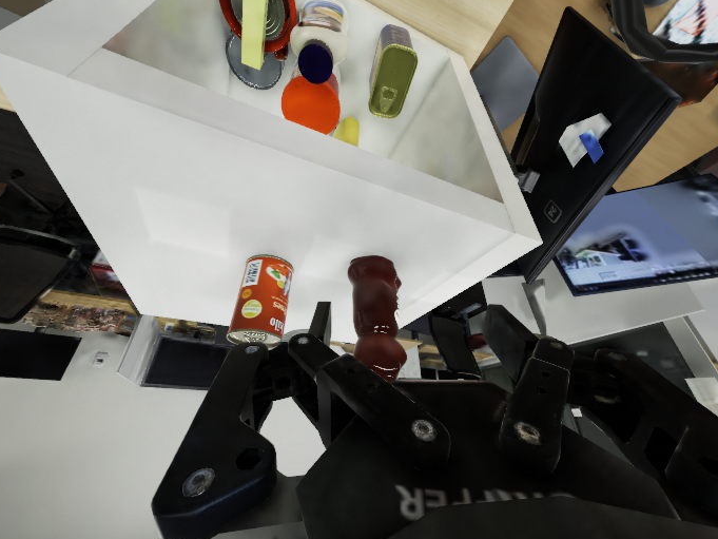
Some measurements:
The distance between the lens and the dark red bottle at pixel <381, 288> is 26.9 cm.
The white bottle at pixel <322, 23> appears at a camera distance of 34.0 cm.
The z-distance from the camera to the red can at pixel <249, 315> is 25.8 cm.
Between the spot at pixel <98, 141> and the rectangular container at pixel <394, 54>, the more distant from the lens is the rectangular container at pixel <394, 54>.
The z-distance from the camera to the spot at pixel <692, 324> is 134.8 cm.
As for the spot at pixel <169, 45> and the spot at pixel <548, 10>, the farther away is the spot at pixel <548, 10>.
